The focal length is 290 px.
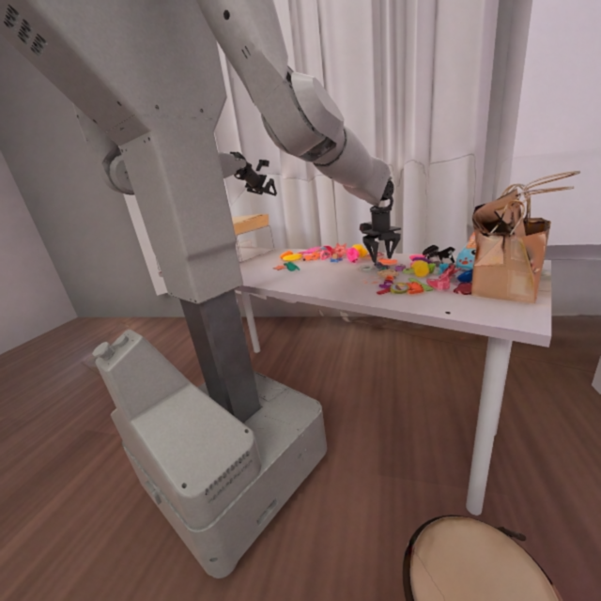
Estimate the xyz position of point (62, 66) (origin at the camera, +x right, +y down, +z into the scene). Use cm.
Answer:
(-43.8, -43.1, 53.8)

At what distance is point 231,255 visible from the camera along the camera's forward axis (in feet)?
2.623

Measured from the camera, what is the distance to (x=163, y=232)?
72.0 cm

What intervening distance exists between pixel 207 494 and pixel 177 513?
0.134 m

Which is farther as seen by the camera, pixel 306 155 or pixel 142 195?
pixel 142 195

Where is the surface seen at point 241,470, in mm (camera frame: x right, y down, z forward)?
(-148, 427, 737)

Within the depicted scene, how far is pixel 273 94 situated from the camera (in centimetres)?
46.7

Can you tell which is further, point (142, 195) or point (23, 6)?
point (142, 195)

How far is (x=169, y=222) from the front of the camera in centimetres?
68.2

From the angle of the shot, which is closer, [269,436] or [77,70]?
[77,70]

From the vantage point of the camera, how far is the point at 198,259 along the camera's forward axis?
72.7cm

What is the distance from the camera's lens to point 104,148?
808 mm

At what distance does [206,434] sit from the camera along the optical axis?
2.406 ft

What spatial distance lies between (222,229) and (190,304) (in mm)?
229

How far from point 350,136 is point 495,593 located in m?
0.793

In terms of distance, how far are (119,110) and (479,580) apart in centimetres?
100.6

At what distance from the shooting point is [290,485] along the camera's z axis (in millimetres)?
897
